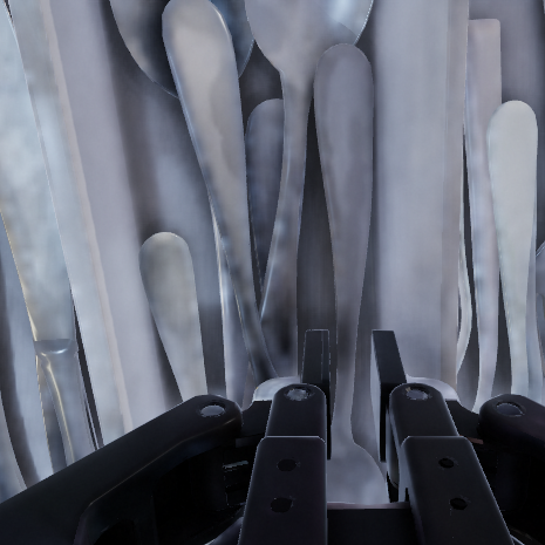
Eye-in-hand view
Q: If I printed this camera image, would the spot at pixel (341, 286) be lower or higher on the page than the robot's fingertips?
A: Higher
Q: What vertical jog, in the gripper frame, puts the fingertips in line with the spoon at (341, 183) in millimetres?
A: 53 millimetres up
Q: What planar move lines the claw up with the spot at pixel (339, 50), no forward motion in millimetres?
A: 3 millimetres to the left / 90 millimetres up
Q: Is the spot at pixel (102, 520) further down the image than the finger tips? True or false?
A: True
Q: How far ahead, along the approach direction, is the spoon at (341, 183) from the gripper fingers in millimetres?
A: 11 millimetres
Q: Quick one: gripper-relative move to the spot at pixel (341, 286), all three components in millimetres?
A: 3 millimetres to the left / 21 millimetres up / 9 millimetres forward
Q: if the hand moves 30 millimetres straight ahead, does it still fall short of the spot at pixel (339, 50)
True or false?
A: False
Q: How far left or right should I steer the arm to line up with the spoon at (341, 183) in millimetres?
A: 3 millimetres to the left
